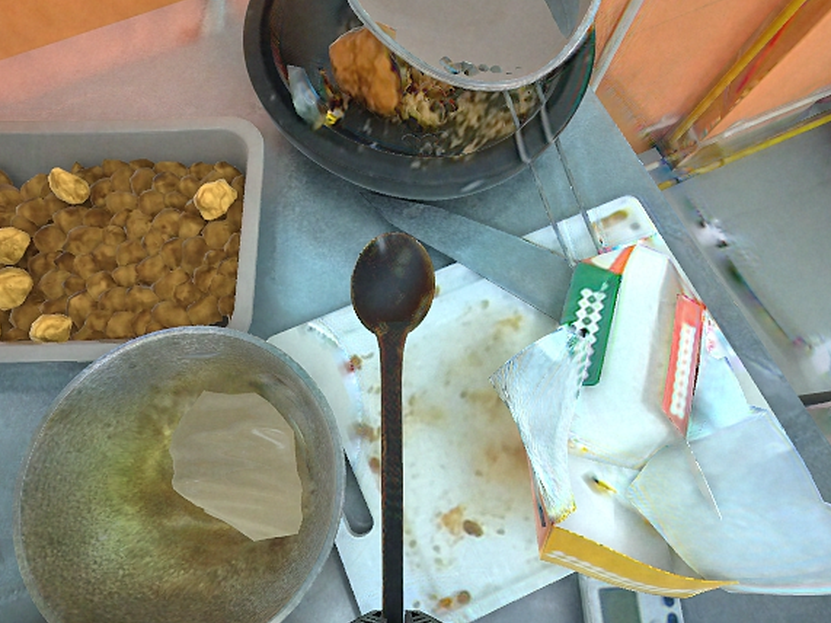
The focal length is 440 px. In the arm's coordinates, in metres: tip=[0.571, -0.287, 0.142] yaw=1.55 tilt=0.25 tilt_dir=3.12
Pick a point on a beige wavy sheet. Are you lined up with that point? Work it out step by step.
Beige wavy sheet: at (264, 497)
Spot straight below the gripper: (396, 536)
Gap right in the image ≈ -0.084 m
Gap up in the image ≈ 0.031 m
Image right, in the arm's axes = (cos(yaw), sin(yaw)) = (cos(1.55), sin(1.55)) = (0.021, 1.000)
Image up, in the arm's axes = (-sin(yaw), cos(yaw)) = (-1.000, 0.021)
Move = gap right · image right + gap up · image up = -0.084 · (0.021, 1.000) + 0.031 · (-1.000, 0.021) = (-0.033, -0.083) m
Goal = tip + move = (0.571, -0.287) + (-0.033, -0.083) = (0.538, -0.370) m
Distance to move = √((-0.033)² + (-0.083)²) = 0.089 m
Lined up (within 0.02 m)? 0.089 ≥ 0.02, so no
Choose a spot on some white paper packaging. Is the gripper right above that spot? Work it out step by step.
White paper packaging: at (769, 530)
Spot straight below the gripper: (396, 536)
Gap right in the image ≈ 0.201 m
Gap up in the image ≈ 0.017 m
Image right, in the arm's axes = (cos(yaw), sin(yaw)) = (cos(1.55), sin(1.55)) = (0.021, 1.000)
Image up, in the arm's axes = (-sin(yaw), cos(yaw)) = (-1.000, 0.021)
Move = gap right · image right + gap up · image up = 0.201 · (0.021, 1.000) + 0.017 · (-1.000, 0.021) = (-0.013, 0.201) m
Goal = tip + move = (0.571, -0.287) + (-0.013, 0.201) = (0.558, -0.086) m
Distance to move = √((-0.013)² + 0.201²) = 0.201 m
Lined up (within 0.02 m)? 0.201 ≥ 0.02, so no
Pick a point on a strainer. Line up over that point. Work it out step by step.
Strainer: at (518, 37)
Spot straight below the gripper: (396, 536)
Gap right in the image ≈ 0.106 m
Gap up in the image ≈ 0.410 m
Image right, in the arm's axes = (cos(yaw), sin(yaw)) = (cos(1.55), sin(1.55)) = (0.021, 1.000)
Image up, in the arm's axes = (-sin(yaw), cos(yaw)) = (-1.000, 0.021)
Move = gap right · image right + gap up · image up = 0.106 · (0.021, 1.000) + 0.410 · (-1.000, 0.021) = (-0.408, 0.115) m
Goal = tip + move = (0.571, -0.287) + (-0.408, 0.115) = (0.163, -0.172) m
Distance to move = √((-0.408)² + 0.115²) = 0.424 m
Lined up to begin with (within 0.02 m)? 0.424 ≥ 0.02, so no
